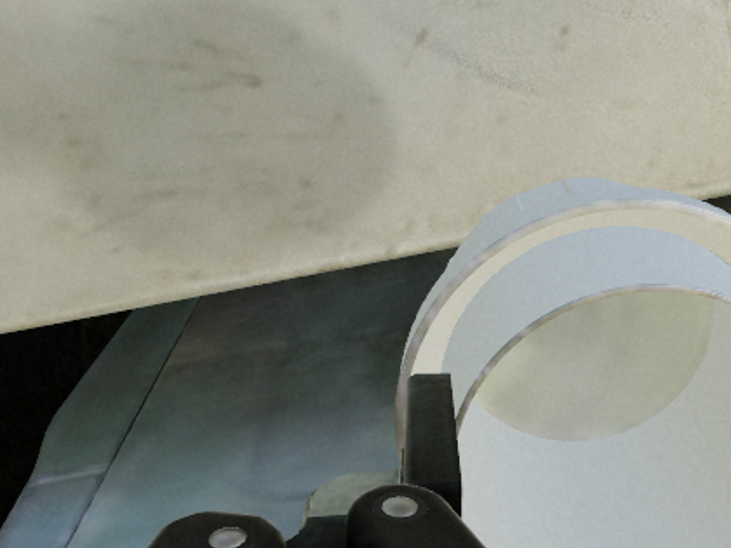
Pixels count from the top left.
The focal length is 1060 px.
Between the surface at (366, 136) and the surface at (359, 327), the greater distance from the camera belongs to the surface at (359, 327).
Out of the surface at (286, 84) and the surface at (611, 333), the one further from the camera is the surface at (286, 84).
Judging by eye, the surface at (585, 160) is 33.0 centimetres from the camera.
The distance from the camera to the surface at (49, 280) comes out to 35.2 centimetres.
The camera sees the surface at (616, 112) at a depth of 32.4 centimetres.
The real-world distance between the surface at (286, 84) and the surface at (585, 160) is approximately 9.5 centimetres.
